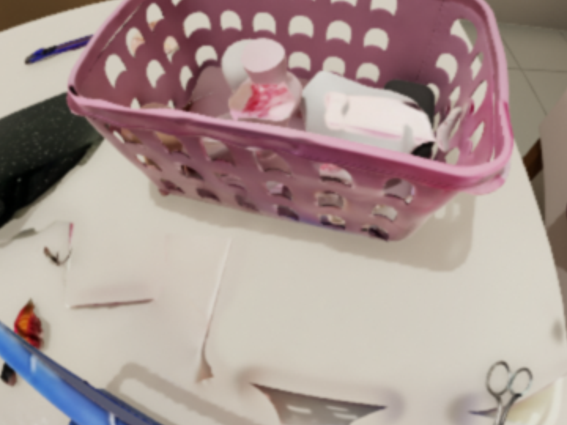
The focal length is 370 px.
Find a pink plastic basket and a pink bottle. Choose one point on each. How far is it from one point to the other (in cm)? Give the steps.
Pink plastic basket: pixel (419, 30), depth ≈ 26.3 cm
Pink bottle: pixel (273, 93), depth ≈ 20.0 cm
Gap in the image plane ≈ 12.2 cm
Depth gap = 26.3 - 20.0 = 6.3 cm
Straight-line distance = sqrt(gap in the image plane^2 + depth gap^2) = sqrt(12.2^2 + 6.3^2) = 13.7 cm
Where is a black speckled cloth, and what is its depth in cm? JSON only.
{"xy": [38, 148], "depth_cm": 28.5}
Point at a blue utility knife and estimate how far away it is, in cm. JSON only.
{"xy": [51, 51], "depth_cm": 37.9}
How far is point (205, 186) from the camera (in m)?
0.241
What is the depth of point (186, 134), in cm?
17.2
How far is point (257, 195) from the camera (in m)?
0.233
